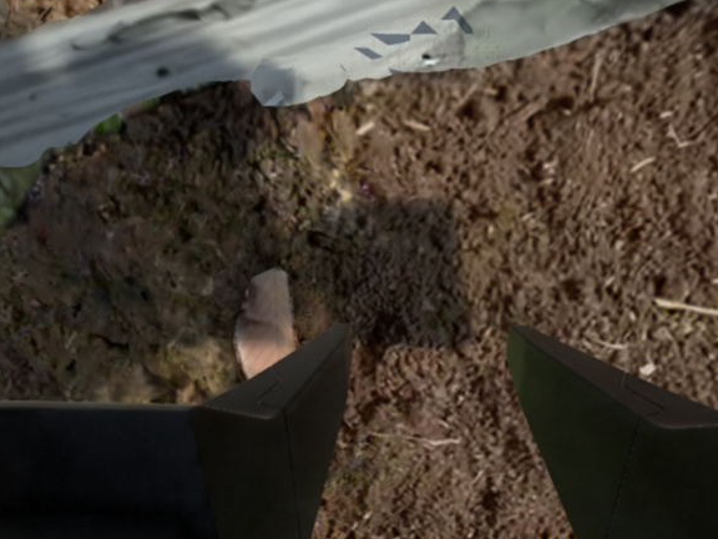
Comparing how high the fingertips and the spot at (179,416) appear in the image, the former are higher.
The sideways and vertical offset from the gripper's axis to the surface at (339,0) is 2.9 cm left and 9.5 cm up.
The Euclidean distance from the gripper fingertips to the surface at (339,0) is 10.5 cm.
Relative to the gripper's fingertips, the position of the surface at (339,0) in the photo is higher.
